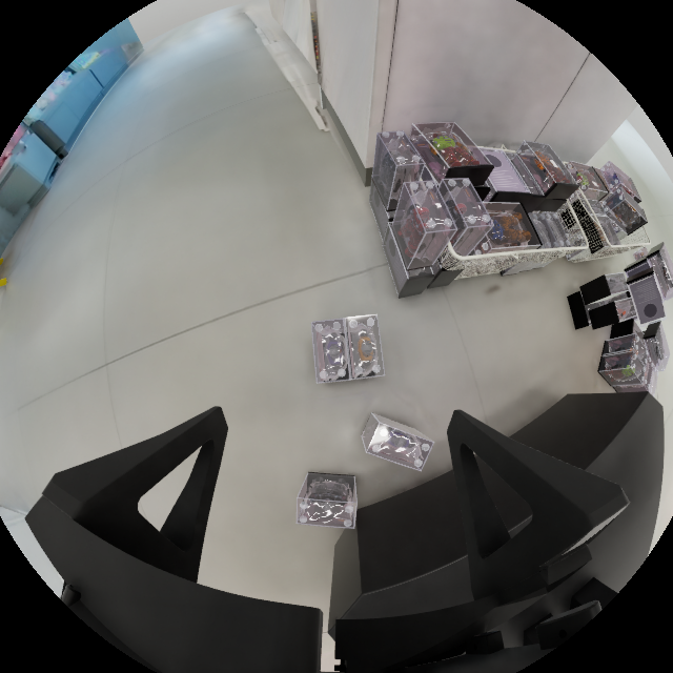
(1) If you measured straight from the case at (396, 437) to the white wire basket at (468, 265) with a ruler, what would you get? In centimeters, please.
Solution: 28.5 centimeters.
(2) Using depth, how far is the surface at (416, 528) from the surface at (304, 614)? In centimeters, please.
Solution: 32.9 centimeters.
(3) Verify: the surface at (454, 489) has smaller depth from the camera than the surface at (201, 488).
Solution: No.
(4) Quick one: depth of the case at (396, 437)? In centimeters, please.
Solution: 32.7 centimeters.
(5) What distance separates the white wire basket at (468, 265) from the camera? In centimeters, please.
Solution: 37.4 centimeters.
